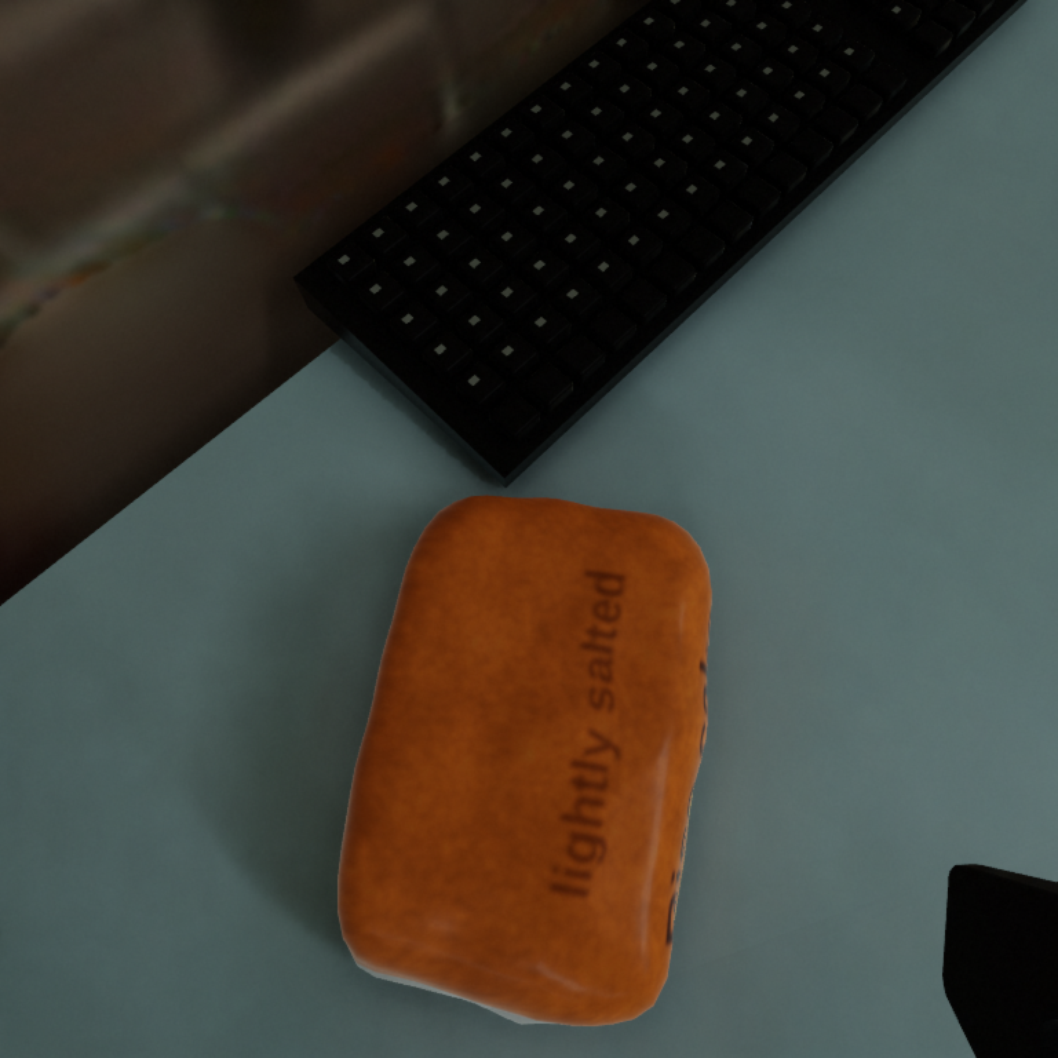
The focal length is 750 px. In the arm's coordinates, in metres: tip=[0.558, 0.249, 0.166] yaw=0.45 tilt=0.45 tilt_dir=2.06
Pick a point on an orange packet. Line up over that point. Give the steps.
Orange packet: at (514, 664)
Going straight down, the gripper lands at: (512, 850)
Error right in the image ≈ 0.000 m
Error up in the image ≈ 0.048 m
Image right, in the arm's axes = (cos(yaw), sin(yaw)) = (cos(0.45), sin(0.45)) = (0.900, 0.435)
Image up, in the arm's axes = (-sin(yaw), cos(yaw)) = (-0.435, 0.900)
Move = error right * image right + error up * image up = 0.000 * (0.900, 0.435) + 0.048 * (-0.435, 0.900) = (-0.021, 0.043) m
New position = tip + move = (0.558, 0.249) + (-0.021, 0.043) = (0.537, 0.292) m
Length of the move = sqrt((-0.021)^2 + 0.043^2) = 0.048 m
Lined up already (within 0.02 m)? 0.048 >= 0.02, so no
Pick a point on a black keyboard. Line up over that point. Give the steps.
Black keyboard: at (513, 331)
Going straight down, the gripper lands at: (512, 850)
Error right in the image ≈ -0.003 m
Error up in the image ≈ 0.196 m
Image right, in the arm's axes = (cos(yaw), sin(yaw)) = (cos(0.45), sin(0.45)) = (0.900, 0.435)
Image up, in the arm's axes = (-sin(yaw), cos(yaw)) = (-0.435, 0.900)
Move = error right * image right + error up * image up = -0.003 * (0.900, 0.435) + 0.196 * (-0.435, 0.900) = (-0.088, 0.175) m
New position = tip + move = (0.558, 0.249) + (-0.088, 0.175) = (0.470, 0.424) m
Length of the move = sqrt((-0.088)^2 + 0.175^2) = 0.196 m
Lined up already (within 0.02 m)? 0.196 >= 0.02, so no
